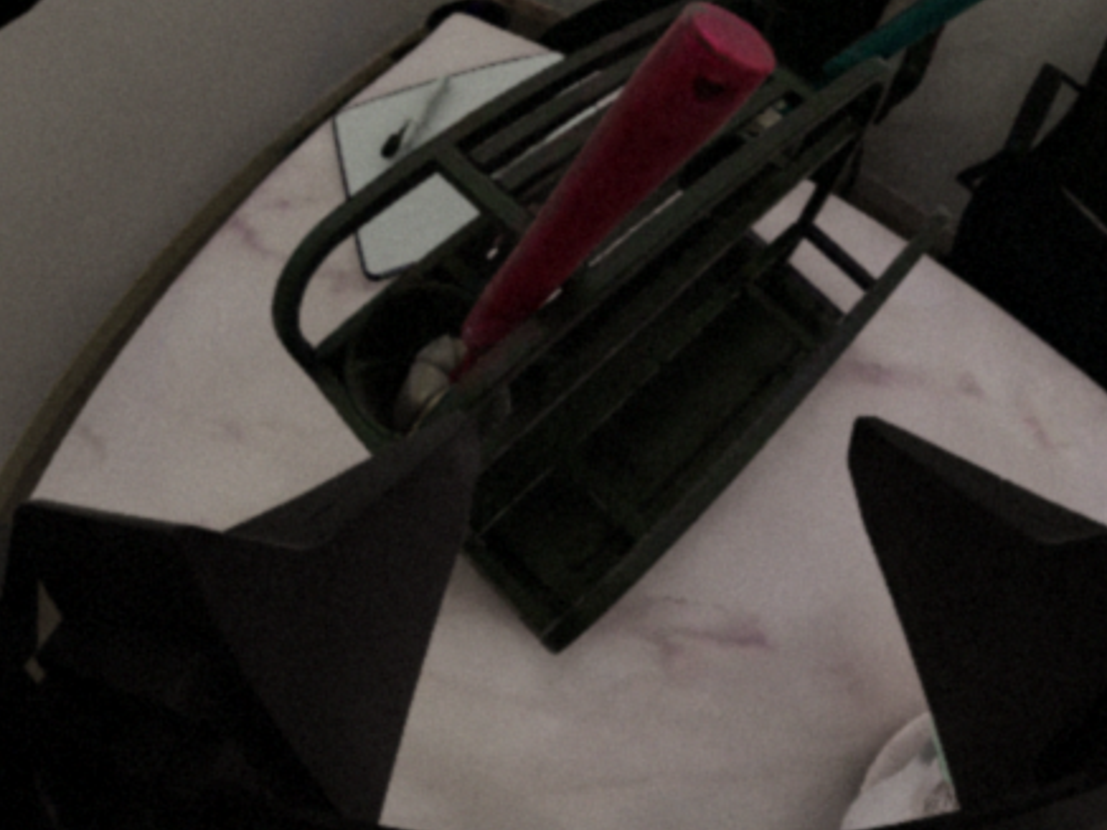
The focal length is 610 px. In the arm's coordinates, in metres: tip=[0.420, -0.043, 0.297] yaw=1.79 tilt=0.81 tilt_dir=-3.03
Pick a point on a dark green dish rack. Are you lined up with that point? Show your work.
Dark green dish rack: at (559, 488)
Spot straight below the gripper: (587, 566)
Offset right in the picture ≈ -0.021 m
Offset up in the picture ≈ 0.055 m
Picture right, in the arm's axes = (cos(yaw), sin(yaw)) = (cos(1.79), sin(1.79)) = (-0.217, 0.976)
Picture up, in the arm's axes = (-sin(yaw), cos(yaw)) = (-0.976, -0.217)
Move = offset right × picture right + offset up × picture up = -0.021 × (-0.217, 0.976) + 0.055 × (-0.976, -0.217) = (-0.049, -0.032) m
New position = tip + move = (0.420, -0.043) + (-0.049, -0.032) = (0.371, -0.075) m
Length of the move = √((-0.049)² + (-0.032)²) = 0.059 m
Lined up (within 0.02 m)? 0.059 ≥ 0.02, so no
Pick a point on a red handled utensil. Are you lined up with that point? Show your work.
Red handled utensil: at (699, 49)
Spot straight below the gripper: (587, 566)
Offset right in the picture ≈ 0.002 m
Offset up in the picture ≈ 0.069 m
Picture right, in the arm's axes = (cos(yaw), sin(yaw)) = (cos(1.79), sin(1.79)) = (-0.217, 0.976)
Picture up, in the arm's axes = (-sin(yaw), cos(yaw)) = (-0.976, -0.217)
Move = offset right × picture right + offset up × picture up = 0.002 × (-0.217, 0.976) + 0.069 × (-0.976, -0.217) = (-0.068, -0.013) m
New position = tip + move = (0.420, -0.043) + (-0.068, -0.013) = (0.352, -0.056) m
Length of the move = √((-0.068)² + (-0.013)²) = 0.069 m
Lined up (within 0.02 m)? 0.069 ≥ 0.02, so no
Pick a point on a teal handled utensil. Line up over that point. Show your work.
Teal handled utensil: at (917, 21)
Spot straight below the gripper: (587, 566)
Offset right in the picture ≈ 0.157 m
Offset up in the picture ≈ 0.253 m
Picture right, in the arm's axes = (cos(yaw), sin(yaw)) = (cos(1.79), sin(1.79)) = (-0.217, 0.976)
Picture up, in the arm's axes = (-sin(yaw), cos(yaw)) = (-0.976, -0.217)
Move = offset right × picture right + offset up × picture up = 0.157 × (-0.217, 0.976) + 0.253 × (-0.976, -0.217) = (-0.281, 0.098) m
New position = tip + move = (0.420, -0.043) + (-0.281, 0.098) = (0.139, 0.055) m
Length of the move = √((-0.281)² + 0.098²) = 0.298 m
Lined up before the move (within 0.02 m)? 0.298 ≥ 0.02, so no
